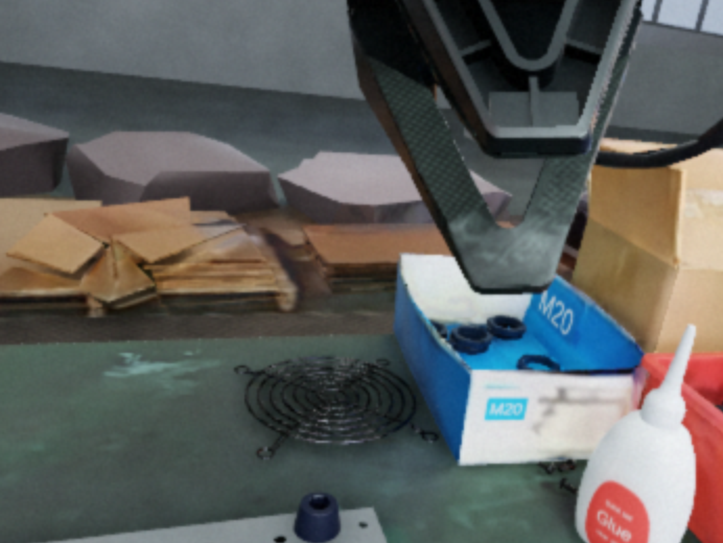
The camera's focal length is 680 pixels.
Can you see whether the white glue bottle at (640,531) or the spot at (675,214) is farther from the camera? the spot at (675,214)
Depth check: which is nearer the camera, the spot at (310,521) or the spot at (356,441)? the spot at (310,521)
Let me know the depth of the spot at (327,418). Don't use digits. three hundred fifty-two millimetres
the depth at the spot at (659,483)? Don't use digits. two hundred thirty-eight millimetres
I'd like to know the distance between the white glue bottle at (640,531) and the spot at (310,521). Don't use digits. one hundred twenty-nine millimetres
